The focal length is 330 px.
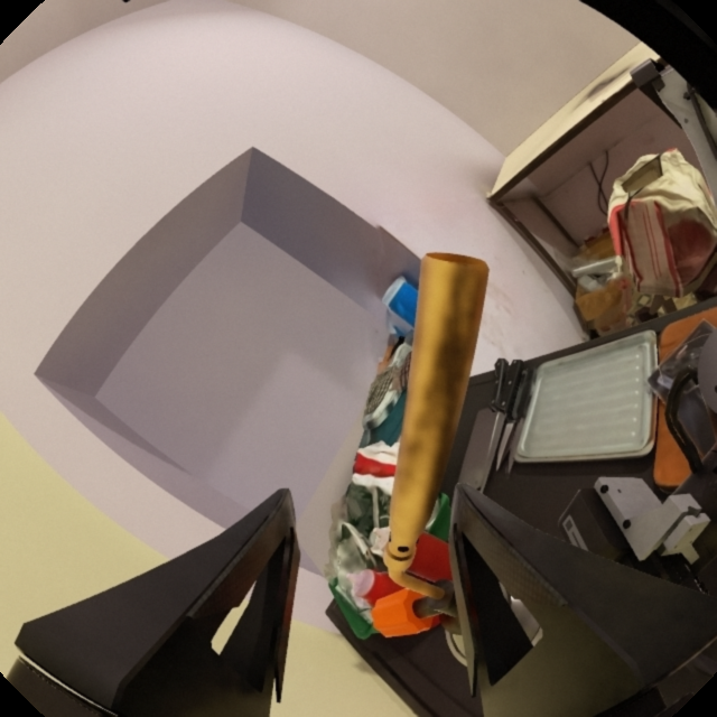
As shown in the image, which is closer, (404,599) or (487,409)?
(404,599)

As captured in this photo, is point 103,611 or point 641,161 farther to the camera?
point 641,161

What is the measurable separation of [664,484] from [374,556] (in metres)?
0.328

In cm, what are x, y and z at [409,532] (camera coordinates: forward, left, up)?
(8.3, -1.4, -4.9)

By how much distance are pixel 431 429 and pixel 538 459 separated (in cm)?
37.2

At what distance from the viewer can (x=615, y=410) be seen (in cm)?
29.8

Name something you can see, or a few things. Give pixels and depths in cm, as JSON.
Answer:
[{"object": "striped cloth bag", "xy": [676, 227], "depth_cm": 37.4}, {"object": "steel cleaver", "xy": [484, 434], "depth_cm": 49.9}, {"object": "rectangular tray", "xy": [590, 404], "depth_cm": 33.8}, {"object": "brass torch nozzle", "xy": [437, 333], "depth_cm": 5.6}]

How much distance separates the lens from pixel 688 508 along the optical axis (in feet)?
0.235

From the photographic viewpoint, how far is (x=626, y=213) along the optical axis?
1.487ft

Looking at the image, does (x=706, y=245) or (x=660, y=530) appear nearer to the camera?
(x=660, y=530)

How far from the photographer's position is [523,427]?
0.413 m

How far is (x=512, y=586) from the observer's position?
0.046 m

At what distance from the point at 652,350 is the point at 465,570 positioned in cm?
37.3

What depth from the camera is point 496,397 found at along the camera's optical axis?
51.0 cm

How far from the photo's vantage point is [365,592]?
0.985 ft

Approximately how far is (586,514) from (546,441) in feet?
0.981

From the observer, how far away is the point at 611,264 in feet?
3.044

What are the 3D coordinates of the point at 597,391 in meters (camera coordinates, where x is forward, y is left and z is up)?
(0.339, -0.303, -0.042)
